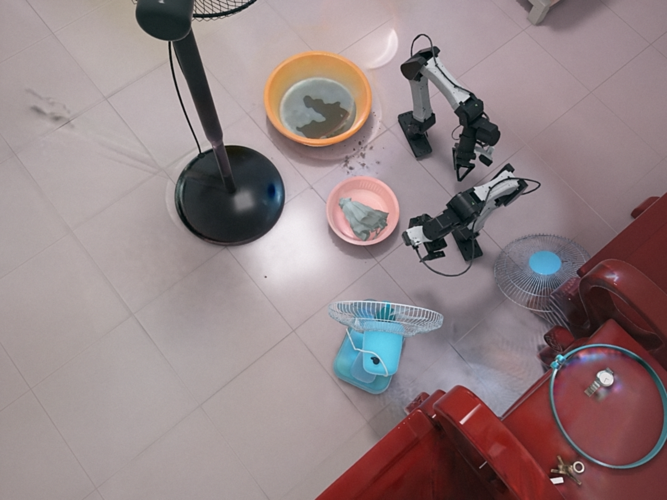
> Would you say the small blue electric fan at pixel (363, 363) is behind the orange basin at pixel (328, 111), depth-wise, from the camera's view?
no
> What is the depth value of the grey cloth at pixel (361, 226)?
approx. 2.04 m
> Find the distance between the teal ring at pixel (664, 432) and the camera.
approx. 1.48 m
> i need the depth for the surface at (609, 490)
approx. 1.43 m
